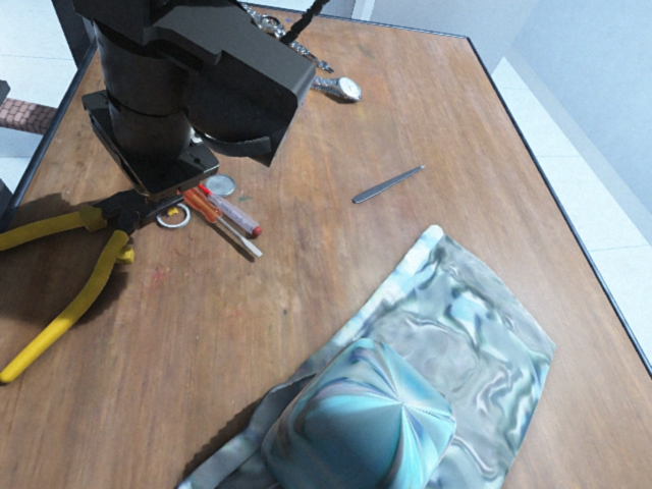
does the camera sit more than 0.2 m from the orange handled screwdriver at <197, 198>
yes
What distance separates the spot at <245, 416> from the camera (m)?
0.324
Seen from the camera, which is farther off, the silver wristwatch at <344, 91> or the yellow handled pliers at <114, 251>?
silver wristwatch
Camera-to-spot at <329, 448> range (m)?
0.226
For this image, determine the depth of the spot at <146, 402>. [m]
0.314
camera to the spot at <331, 307> distance pls
[m]
0.399
Find the depth of the spot at <19, 214>. [m]
0.381
Depth estimate for the spot at <149, 347>, please. [m]
0.338
